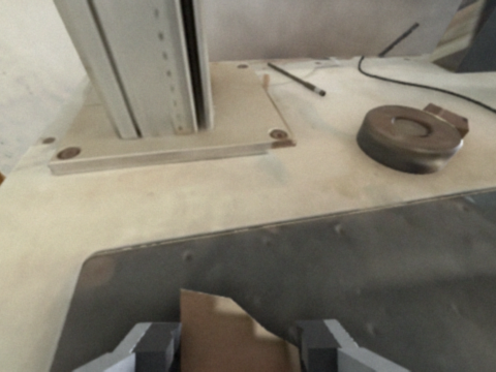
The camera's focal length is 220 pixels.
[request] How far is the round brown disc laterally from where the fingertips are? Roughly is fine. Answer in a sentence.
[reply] The horizontal offset in the image from the tool tip to the round brown disc is 5 inches to the right.
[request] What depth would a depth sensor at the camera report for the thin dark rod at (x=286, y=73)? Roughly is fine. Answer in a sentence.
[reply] From the viewpoint of this photo, the thin dark rod at (x=286, y=73) is 11 inches away.
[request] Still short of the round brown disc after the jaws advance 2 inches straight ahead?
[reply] yep
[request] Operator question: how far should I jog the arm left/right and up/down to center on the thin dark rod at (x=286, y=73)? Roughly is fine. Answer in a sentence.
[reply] The end effector points straight at the thin dark rod at (x=286, y=73) after shifting 2 inches to the right and 8 inches up.
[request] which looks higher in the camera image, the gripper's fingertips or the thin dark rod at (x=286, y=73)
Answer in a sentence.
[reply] In the camera image, the thin dark rod at (x=286, y=73) appears higher than the gripper's fingertips.
